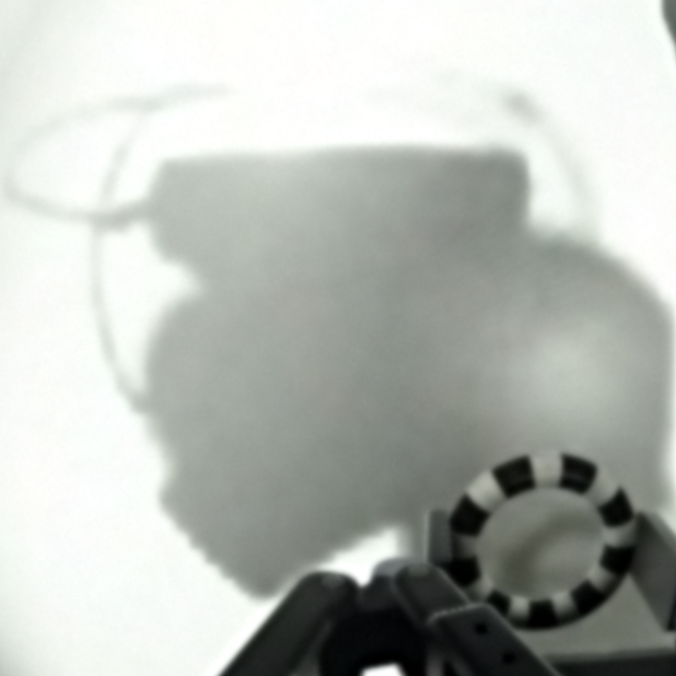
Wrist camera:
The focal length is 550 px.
### Let me check the distance from the spot at (x=551, y=566) to the spot at (x=159, y=144).
[1] 11 in
[2] 15 in
1

### Please compute the straight-line distance between the spot at (x=612, y=431) and the spot at (x=527, y=41).
[1] 26 in
[2] 7 in
[3] 48 in
[4] 14 in
2

### Tell me the distance between the camera and the spot at (x=551, y=566).
[1] 9 in
[2] 16 in
1

### Give me the range from the camera to the spot at (x=527, y=41).
[1] 8 in
[2] 19 in
1

### Tell which is farther away: the spot at (x=525, y=531) or the spot at (x=78, y=570).
[1] the spot at (x=78, y=570)
[2] the spot at (x=525, y=531)
1

### How far does the camera sit from the spot at (x=159, y=144)?
[1] 7 in
[2] 5 in
[3] 10 in
[4] 3 in
3

### Is the spot at (x=612, y=431) at less than 20 in from the camera?
[1] Yes
[2] No
1

